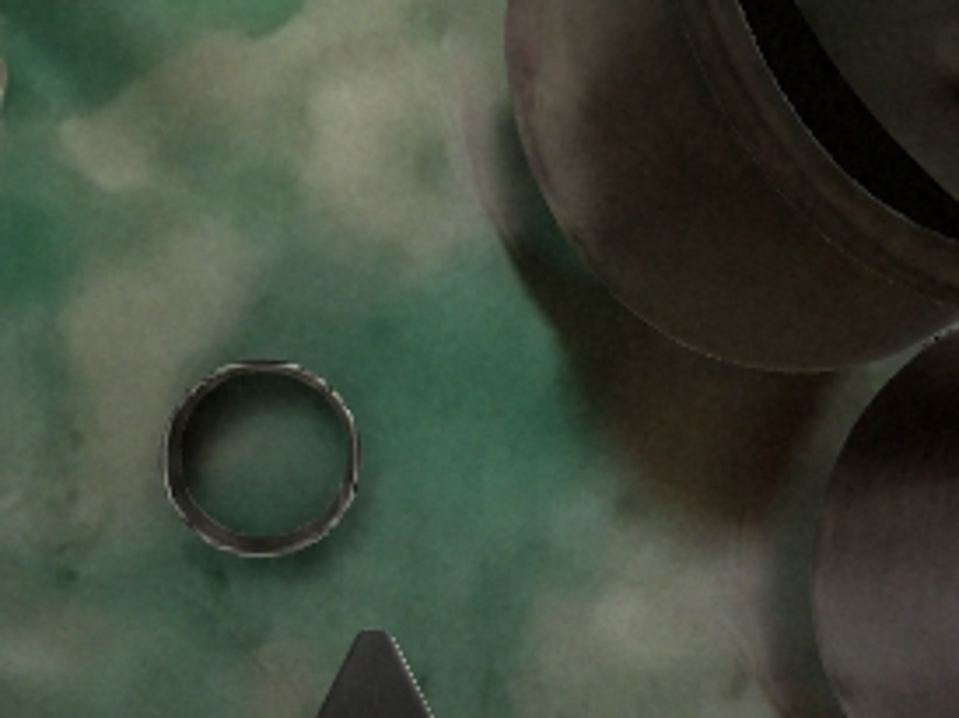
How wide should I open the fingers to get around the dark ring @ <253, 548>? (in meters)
0.058 m
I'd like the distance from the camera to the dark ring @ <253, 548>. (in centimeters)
20.0 cm
